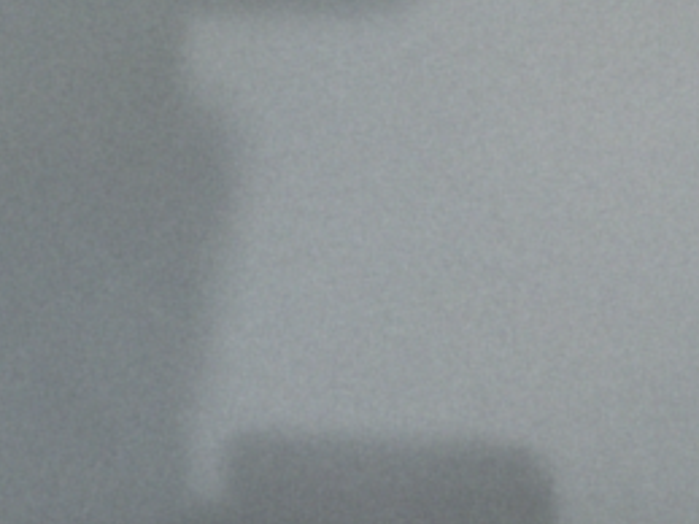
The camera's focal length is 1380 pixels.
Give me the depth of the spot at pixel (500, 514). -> 4.8 inches
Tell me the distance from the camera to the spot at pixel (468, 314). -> 4.7 inches
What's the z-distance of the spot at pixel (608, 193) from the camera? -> 4.6 inches
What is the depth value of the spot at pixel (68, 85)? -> 4.5 inches
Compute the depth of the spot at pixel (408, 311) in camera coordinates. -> 4.7 inches
